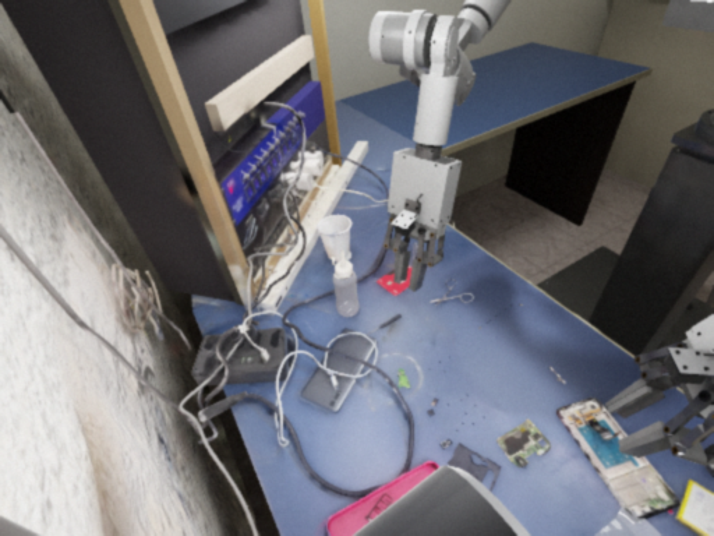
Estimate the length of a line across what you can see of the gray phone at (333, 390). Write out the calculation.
True span ≈ 7.5 cm
Opposite edges: (308, 378), (347, 397)
Span in the image = √((347 − 308)² + (397 − 378)²) = 43 px
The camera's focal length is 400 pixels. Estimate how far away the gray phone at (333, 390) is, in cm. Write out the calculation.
Depth = focal length × true span ÷ span in the image = 400 × 7.5 ÷ 43 = 69.8 cm
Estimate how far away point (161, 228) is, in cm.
72.3
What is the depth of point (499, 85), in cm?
158.9
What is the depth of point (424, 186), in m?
0.564
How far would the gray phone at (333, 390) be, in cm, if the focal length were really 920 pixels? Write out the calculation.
Depth = focal length × true span ÷ span in the image = 920 × 7.5 ÷ 43 = 160.5 cm
